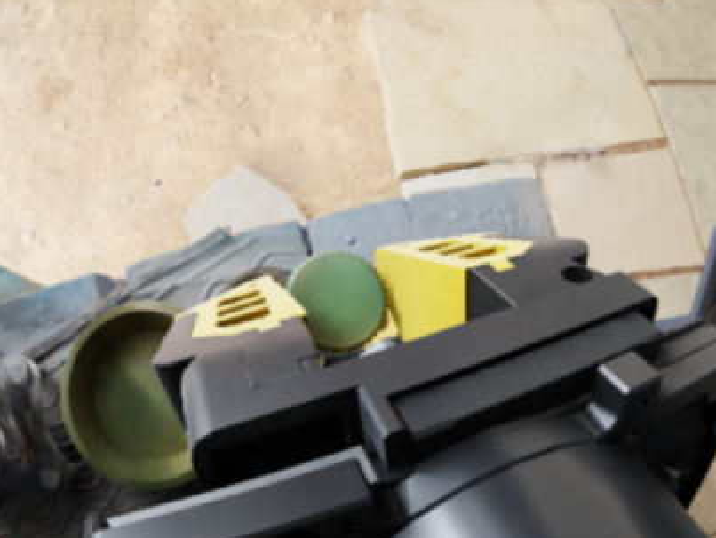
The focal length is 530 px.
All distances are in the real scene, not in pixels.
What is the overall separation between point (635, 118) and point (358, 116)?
91.8cm

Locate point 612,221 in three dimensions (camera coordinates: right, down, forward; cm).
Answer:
(76.2, -15.7, 147.0)

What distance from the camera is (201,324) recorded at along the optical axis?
0.325ft

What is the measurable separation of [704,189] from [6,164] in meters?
2.336

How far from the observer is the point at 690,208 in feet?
4.952

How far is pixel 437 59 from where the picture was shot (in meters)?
1.531

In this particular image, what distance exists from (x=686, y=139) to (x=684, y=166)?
11.1 centimetres

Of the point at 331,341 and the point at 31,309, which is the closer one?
the point at 331,341

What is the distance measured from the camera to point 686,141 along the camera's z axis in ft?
5.129

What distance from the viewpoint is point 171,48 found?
160.7 centimetres

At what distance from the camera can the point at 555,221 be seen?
145.5 cm

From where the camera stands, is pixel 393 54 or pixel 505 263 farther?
pixel 393 54

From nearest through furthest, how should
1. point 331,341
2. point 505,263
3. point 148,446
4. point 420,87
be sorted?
point 505,263
point 331,341
point 148,446
point 420,87

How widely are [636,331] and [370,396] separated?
0.129ft

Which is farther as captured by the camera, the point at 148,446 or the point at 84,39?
the point at 84,39

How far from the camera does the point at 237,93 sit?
157.5 cm

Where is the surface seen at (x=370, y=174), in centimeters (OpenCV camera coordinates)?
(3.5, -26.9, 150.0)

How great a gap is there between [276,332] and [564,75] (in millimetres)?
1755

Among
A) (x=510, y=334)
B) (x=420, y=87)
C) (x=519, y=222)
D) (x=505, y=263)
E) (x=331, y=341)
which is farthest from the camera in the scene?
(x=420, y=87)

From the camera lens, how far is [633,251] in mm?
1457

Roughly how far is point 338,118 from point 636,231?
0.969 metres

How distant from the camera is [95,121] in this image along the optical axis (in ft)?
5.029

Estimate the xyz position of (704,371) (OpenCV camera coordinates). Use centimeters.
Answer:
(5.1, 1.4, 6.5)
